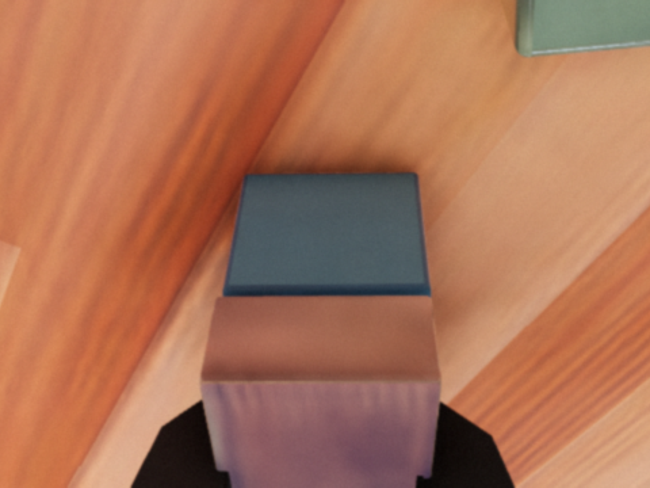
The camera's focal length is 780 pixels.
- Now determine: point (102, 359) or the natural wood block at (263, 380), which is farther from the camera? Tell me briefly.
- The farther one is point (102, 359).
- Let me know the depth of point (16, 351). (Unit: inches) Tell me briefly.
- Around 6.2 inches.
- What is the direct line distance between the natural wood block at (263, 380) and point (88, 157)? (Unit: inches) Tell me briefly.
- ~2.1 inches
- Is the distance from the camera to point (442, 471) smaller than the distance from the camera to point (324, 166)? Answer yes or no.
- yes
- Work out how far point (122, 90) is from point (442, 471). (Unit: inches) Tell me briefly.
- Straight line: 2.8 inches.
